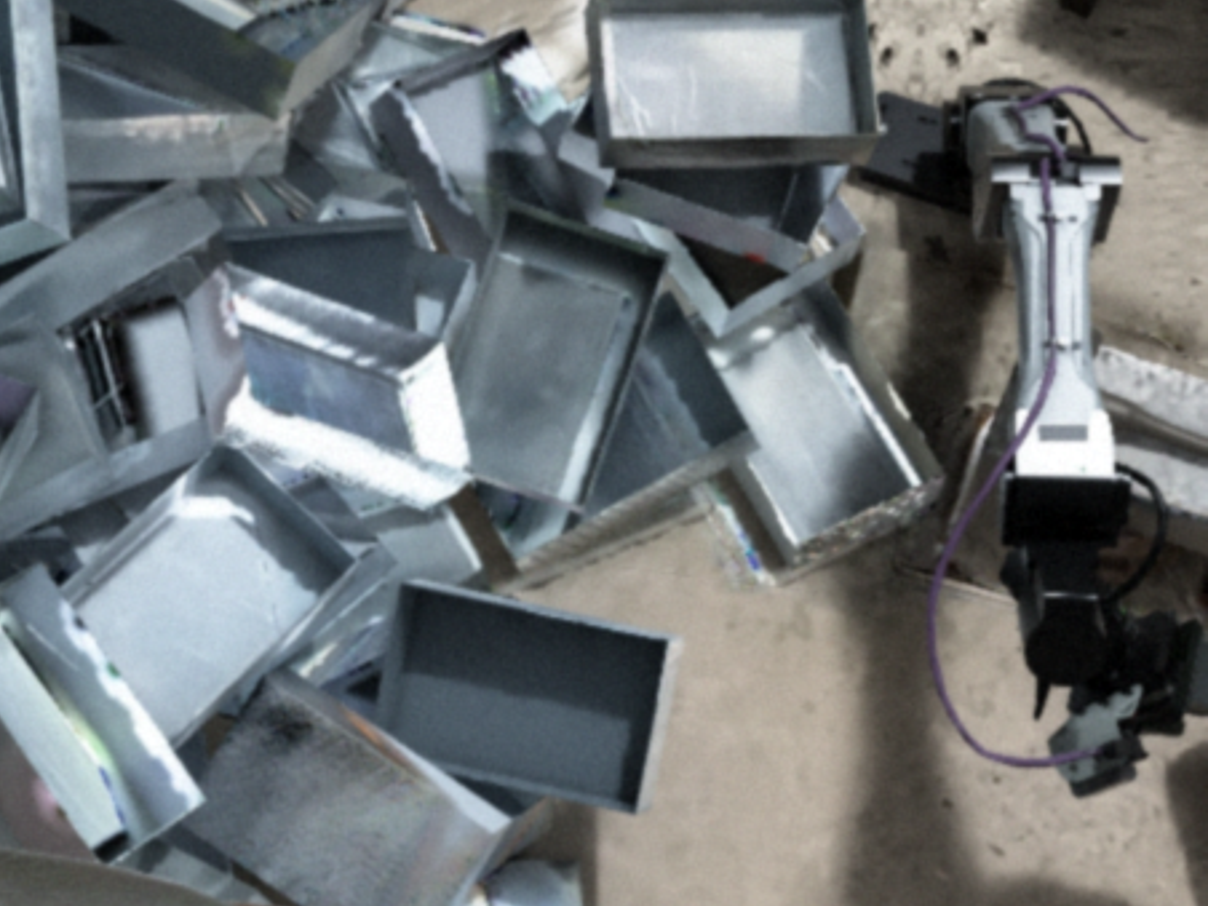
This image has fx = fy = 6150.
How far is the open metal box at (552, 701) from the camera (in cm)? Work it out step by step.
Physical size ≈ 21.2 cm
Opposite edges: (385, 666), (665, 726)
Size in pixels = √((665 - 385)² + (726 - 666)²) = 286 px
Depth = focal length · physical size / size in pixels = 6150 · 21.2 / 286 = 455.9 cm
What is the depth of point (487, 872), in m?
4.442
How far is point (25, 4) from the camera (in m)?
4.308
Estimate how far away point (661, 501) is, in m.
4.600
